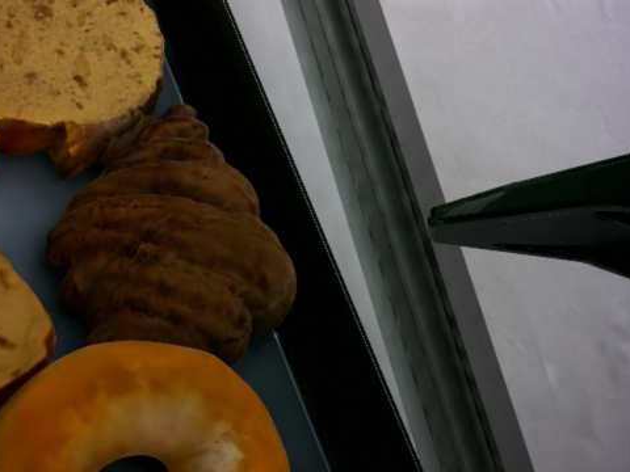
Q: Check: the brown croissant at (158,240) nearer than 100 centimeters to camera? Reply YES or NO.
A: YES.
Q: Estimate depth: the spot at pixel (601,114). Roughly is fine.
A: 81 centimeters.
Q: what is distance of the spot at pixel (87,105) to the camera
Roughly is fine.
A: 68 centimeters.
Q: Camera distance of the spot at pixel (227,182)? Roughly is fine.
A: 68 centimeters.
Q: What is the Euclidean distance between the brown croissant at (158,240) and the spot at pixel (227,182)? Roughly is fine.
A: 4 centimeters.
